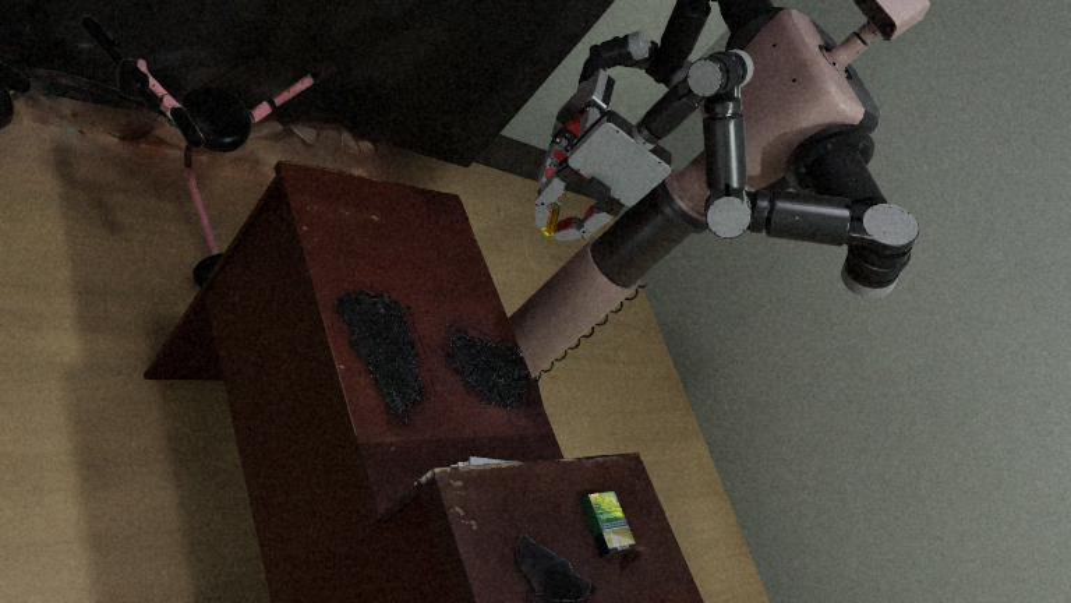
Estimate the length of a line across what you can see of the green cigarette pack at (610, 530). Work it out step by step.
Real size ≈ 9.7 cm
Opposite edges: (596, 494), (619, 553)
Apparent size = √((619 − 596)² + (553 − 494)²) = 63 px
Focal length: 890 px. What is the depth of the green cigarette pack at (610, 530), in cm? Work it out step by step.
Distance = focal length × real size ÷ apparent size = 890 × 9.7 ÷ 63 = 137.0 cm
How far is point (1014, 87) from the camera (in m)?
2.748
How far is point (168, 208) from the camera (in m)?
2.486
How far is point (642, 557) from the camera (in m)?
1.430
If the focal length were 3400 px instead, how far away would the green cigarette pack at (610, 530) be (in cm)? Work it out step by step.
Distance = focal length × real size ÷ apparent size = 3400 × 9.7 ÷ 63 = 523.5 cm
